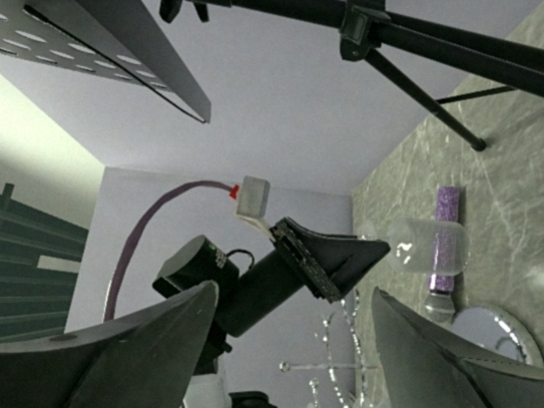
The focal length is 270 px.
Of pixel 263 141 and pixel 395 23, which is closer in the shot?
pixel 395 23

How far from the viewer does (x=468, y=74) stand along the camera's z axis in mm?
463

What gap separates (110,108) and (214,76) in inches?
11.40

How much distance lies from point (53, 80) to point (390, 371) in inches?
30.14

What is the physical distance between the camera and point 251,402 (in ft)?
1.451

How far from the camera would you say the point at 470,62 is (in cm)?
18.7

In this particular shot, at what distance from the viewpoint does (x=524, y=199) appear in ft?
1.049

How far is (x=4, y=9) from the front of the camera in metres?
0.247

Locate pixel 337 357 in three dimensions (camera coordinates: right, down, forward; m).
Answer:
(0.231, 0.532, 0.844)

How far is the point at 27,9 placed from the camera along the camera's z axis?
8.78 inches

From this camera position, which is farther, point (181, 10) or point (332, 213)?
point (332, 213)

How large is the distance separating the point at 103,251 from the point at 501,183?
1.026 meters

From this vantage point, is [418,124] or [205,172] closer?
[418,124]

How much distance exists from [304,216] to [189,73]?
0.763 meters

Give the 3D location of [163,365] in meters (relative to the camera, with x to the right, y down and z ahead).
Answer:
(-0.037, 0.057, 0.094)

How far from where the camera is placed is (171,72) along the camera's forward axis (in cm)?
23.5

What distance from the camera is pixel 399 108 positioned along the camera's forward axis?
22.23 inches
